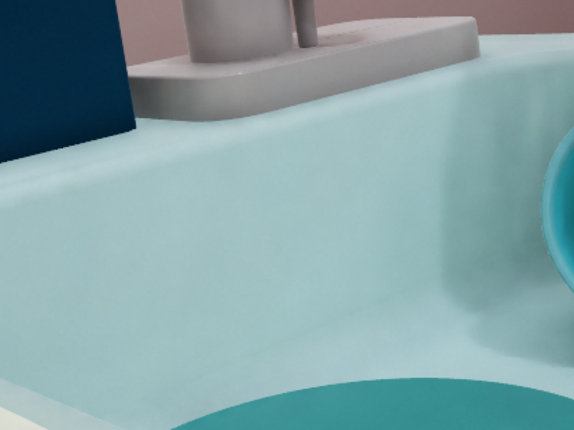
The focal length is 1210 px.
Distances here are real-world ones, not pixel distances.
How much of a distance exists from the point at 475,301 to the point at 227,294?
0.07m

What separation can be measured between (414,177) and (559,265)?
0.05 metres

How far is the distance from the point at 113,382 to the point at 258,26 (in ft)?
0.31

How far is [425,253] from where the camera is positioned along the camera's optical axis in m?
0.29

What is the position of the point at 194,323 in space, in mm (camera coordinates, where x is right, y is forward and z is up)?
(-19, 249, -22)

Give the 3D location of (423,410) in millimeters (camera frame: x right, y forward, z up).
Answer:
(25, 224, -36)

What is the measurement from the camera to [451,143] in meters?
0.30

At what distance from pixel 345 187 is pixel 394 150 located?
1.8 centimetres

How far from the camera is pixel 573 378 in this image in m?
0.25

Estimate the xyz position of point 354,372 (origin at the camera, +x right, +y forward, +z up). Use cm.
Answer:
(1.5, 26.6, -3.5)

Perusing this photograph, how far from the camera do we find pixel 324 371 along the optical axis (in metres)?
0.27

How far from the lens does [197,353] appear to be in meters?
0.25

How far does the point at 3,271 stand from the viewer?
0.731 feet

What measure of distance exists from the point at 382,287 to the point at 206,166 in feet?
0.19

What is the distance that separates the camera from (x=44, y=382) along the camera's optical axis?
228mm

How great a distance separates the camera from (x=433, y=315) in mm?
289

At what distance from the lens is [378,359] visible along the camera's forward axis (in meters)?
0.27

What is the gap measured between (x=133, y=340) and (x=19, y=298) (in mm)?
26
